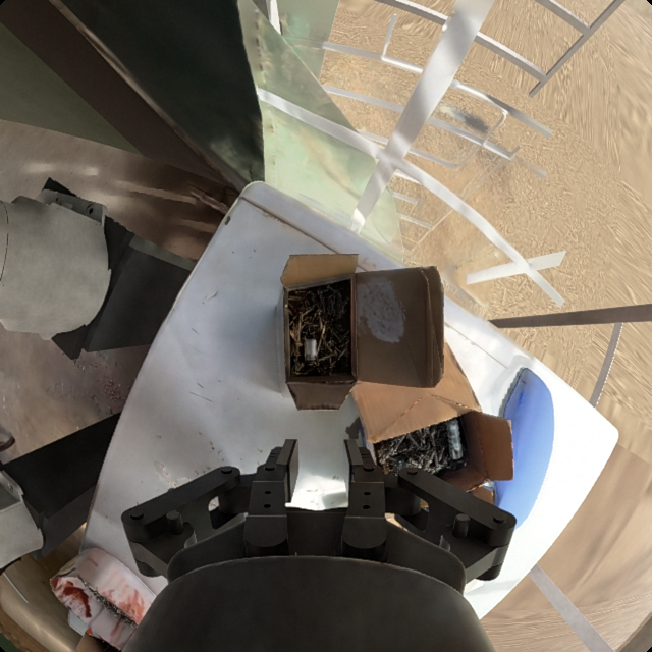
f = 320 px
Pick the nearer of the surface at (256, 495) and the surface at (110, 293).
Pretty sure it's the surface at (256, 495).
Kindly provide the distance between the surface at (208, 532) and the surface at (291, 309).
About 205 mm, straight-line.
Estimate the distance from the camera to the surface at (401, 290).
It's about 232 mm away.
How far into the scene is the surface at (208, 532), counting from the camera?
Looks like 99 mm.
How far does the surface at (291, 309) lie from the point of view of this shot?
About 280 mm.
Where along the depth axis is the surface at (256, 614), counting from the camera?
Close to 29 mm.
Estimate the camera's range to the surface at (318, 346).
Somewhere near 273 mm.
